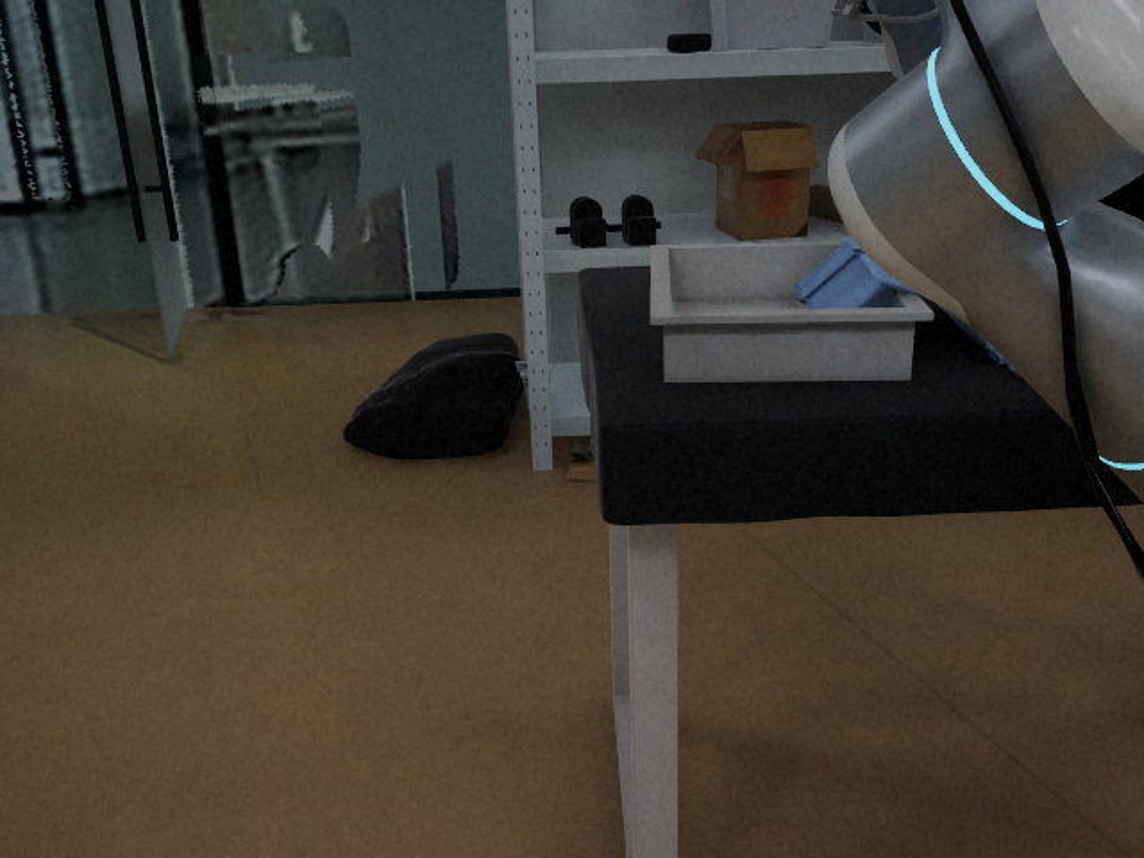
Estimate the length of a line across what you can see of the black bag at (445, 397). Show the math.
True size ≈ 49.4 cm
Edges: (354, 408), (523, 389)
Size in the image = √((523 − 354)² + (408 − 389)²) = 170 px
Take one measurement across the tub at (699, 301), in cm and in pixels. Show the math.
True size ≈ 27.6 cm
Edges: (650, 313), (931, 310)
Size in the image = √((931 − 650)² + (313 − 310)²) = 281 px
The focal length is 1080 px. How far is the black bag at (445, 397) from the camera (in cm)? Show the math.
Distance from the camera = focal length × true size / size in the image = 1080 × 49.4 / 170 = 313.8 cm
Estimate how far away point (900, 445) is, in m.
1.01
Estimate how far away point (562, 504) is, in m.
2.64
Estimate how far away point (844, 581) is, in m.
2.25
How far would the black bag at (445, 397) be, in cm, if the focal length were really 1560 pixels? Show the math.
Distance from the camera = focal length × true size / size in the image = 1560 × 49.4 / 170 = 453.3 cm
